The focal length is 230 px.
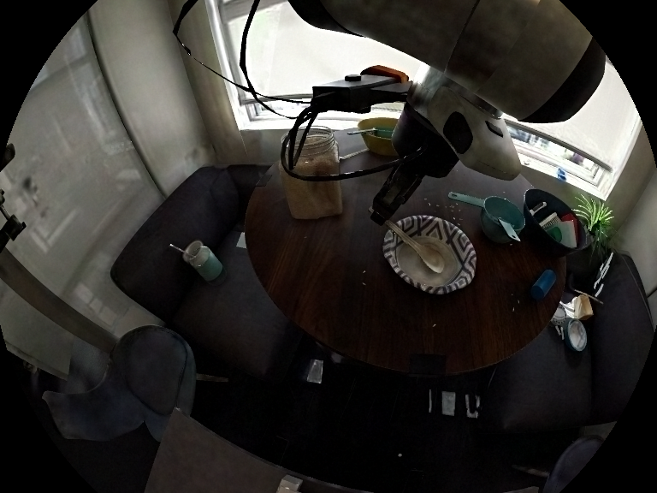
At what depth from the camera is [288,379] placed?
1.190m

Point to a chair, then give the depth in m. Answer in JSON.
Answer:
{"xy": [144, 361], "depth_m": 0.842}

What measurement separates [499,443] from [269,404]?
4.575 ft

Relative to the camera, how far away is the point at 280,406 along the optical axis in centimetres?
108.7

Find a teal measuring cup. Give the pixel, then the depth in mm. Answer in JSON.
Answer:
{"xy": [507, 210], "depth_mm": 362}

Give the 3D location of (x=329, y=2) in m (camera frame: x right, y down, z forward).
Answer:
(0.001, -0.119, 0.068)

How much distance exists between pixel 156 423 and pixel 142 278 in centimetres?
71.3

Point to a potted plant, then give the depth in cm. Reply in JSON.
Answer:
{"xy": [589, 231], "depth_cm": 75.9}

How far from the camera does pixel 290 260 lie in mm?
383

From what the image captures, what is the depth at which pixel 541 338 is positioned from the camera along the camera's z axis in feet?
2.562

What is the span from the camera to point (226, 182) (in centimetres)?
123.4

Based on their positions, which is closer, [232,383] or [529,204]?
[529,204]

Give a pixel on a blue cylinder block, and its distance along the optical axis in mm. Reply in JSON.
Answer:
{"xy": [542, 282], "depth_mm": 266}

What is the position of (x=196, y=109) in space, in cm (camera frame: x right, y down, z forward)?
(-96.9, -100.7, 130.7)

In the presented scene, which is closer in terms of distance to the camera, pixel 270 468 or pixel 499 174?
pixel 499 174

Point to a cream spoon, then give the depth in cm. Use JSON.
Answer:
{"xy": [436, 262], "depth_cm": 32.6}

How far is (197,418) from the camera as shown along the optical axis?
3.321 feet

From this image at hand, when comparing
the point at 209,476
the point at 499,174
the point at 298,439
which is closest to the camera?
the point at 499,174

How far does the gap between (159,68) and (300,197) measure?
60.71 inches

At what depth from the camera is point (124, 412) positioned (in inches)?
24.40

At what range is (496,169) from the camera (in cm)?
13.2

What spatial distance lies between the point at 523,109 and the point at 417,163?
140 millimetres
